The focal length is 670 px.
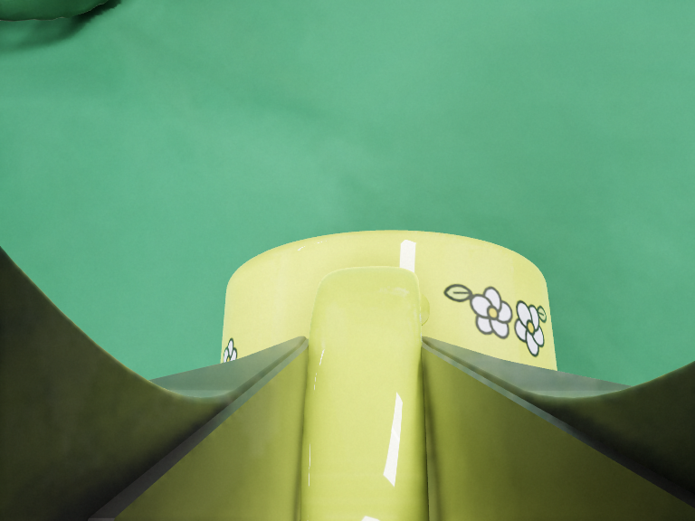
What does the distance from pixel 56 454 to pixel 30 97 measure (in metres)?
0.283

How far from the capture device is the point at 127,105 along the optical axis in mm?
266

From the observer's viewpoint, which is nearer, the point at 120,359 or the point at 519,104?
the point at 120,359

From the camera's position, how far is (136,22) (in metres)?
0.286

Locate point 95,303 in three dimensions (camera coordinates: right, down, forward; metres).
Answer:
(-0.093, 0.016, 0.247)

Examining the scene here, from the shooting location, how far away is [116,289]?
0.816 feet

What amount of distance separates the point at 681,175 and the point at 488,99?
0.078 metres

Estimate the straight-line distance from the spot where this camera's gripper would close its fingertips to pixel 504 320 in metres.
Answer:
0.040

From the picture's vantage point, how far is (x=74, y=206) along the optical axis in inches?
10.24

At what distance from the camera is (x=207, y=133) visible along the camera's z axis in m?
0.263

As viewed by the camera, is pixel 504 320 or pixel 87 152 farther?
pixel 87 152

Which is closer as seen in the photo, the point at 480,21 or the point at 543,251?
the point at 543,251

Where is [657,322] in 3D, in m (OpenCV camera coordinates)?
(0.109, 0.022, 0.237)

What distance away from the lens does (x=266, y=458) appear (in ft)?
0.206

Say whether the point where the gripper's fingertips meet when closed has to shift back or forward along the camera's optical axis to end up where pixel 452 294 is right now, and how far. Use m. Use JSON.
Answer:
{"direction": "forward", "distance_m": 0.021}

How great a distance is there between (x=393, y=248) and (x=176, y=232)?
0.451 ft

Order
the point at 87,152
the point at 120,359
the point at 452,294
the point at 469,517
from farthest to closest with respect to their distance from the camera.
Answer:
1. the point at 87,152
2. the point at 120,359
3. the point at 452,294
4. the point at 469,517

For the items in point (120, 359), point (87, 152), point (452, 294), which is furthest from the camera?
point (87, 152)

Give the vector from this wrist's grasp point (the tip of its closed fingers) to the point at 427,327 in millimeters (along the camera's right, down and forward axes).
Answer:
(14, -3, 17)

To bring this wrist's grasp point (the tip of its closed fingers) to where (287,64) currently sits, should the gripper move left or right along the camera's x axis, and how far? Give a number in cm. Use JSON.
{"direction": "left", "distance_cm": 2.6}

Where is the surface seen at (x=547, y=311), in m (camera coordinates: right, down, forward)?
(0.047, 0.012, 0.158)

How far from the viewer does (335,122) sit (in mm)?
265

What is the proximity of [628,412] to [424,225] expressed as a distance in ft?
0.718

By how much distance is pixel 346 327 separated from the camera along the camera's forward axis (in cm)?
10.0

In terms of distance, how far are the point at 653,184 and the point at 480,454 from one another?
220 mm

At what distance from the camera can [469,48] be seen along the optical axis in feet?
0.900

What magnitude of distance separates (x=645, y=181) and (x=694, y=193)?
1.8cm
